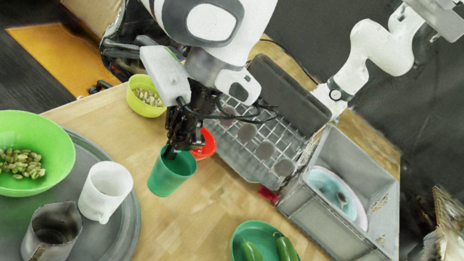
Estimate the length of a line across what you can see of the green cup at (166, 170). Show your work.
Actual span ≈ 6.6 cm
Opposite edges: (153, 164), (187, 180)
Span in the image = √((187 − 153)² + (180 − 164)²) = 38 px
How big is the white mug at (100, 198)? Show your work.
Actual span ≈ 10.4 cm
Opposite edges: (90, 219), (118, 163)
Span in the image = √((118 − 90)² + (219 − 163)²) = 63 px
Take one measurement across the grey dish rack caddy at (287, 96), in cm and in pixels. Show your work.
Actual span ≈ 30.3 cm
Opposite edges: (249, 63), (322, 126)
Span in the image = √((322 − 249)² + (126 − 63)²) = 96 px
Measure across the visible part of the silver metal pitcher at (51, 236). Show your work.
Actual span ≈ 6.5 cm
Opposite edges: (28, 225), (72, 247)
Span in the image = √((72 − 28)² + (247 − 225)²) = 49 px
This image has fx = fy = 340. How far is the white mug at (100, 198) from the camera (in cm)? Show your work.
Depth = focal length × actual span / span in the image = 340 × 10.4 / 63 = 56.1 cm
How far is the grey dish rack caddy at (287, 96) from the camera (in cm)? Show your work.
Depth = focal length × actual span / span in the image = 340 × 30.3 / 96 = 107.3 cm
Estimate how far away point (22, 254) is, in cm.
47.8
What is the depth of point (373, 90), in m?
1.64
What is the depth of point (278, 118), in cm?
111.5
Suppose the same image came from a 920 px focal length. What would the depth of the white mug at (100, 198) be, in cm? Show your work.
Depth = focal length × actual span / span in the image = 920 × 10.4 / 63 = 151.9 cm
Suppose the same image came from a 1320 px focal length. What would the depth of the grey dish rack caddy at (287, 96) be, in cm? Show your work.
Depth = focal length × actual span / span in the image = 1320 × 30.3 / 96 = 416.6 cm
